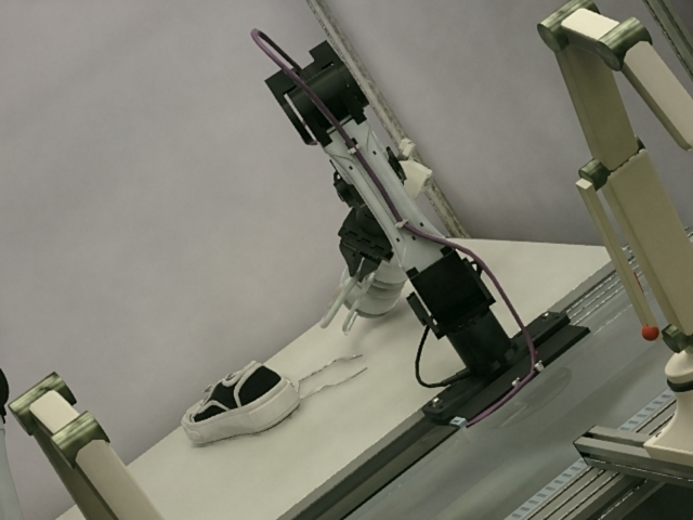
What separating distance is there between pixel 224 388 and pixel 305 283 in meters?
0.382

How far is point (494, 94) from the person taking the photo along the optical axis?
3.323 meters

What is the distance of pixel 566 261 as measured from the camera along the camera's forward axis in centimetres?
322.5

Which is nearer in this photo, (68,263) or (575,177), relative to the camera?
(575,177)

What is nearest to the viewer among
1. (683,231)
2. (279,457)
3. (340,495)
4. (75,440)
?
(75,440)

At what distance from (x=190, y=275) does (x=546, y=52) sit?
2.596 feet

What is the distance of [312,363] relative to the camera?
3.530 meters

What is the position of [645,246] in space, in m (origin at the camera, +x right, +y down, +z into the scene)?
(0.258, -0.012, 2.154)

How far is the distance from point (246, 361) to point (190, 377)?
0.291 ft

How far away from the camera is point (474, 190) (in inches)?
142.82

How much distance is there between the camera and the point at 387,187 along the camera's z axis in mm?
2932

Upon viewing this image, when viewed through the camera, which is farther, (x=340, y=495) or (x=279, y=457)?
(x=279, y=457)

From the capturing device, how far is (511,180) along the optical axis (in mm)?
3463

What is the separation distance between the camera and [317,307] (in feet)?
12.227

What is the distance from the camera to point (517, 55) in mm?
3178

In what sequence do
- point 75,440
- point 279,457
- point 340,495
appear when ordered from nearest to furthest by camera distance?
point 75,440 → point 340,495 → point 279,457

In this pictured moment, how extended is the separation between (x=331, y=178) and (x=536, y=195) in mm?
423

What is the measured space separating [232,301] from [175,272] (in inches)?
3.78

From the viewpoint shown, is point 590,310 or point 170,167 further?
point 170,167

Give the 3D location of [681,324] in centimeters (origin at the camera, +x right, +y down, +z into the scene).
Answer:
(29.4, 5.7, 219.8)

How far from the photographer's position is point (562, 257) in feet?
10.678

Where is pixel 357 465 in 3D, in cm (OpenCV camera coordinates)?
(1.4, 24.7, 301.2)

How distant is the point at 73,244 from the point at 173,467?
37.1cm
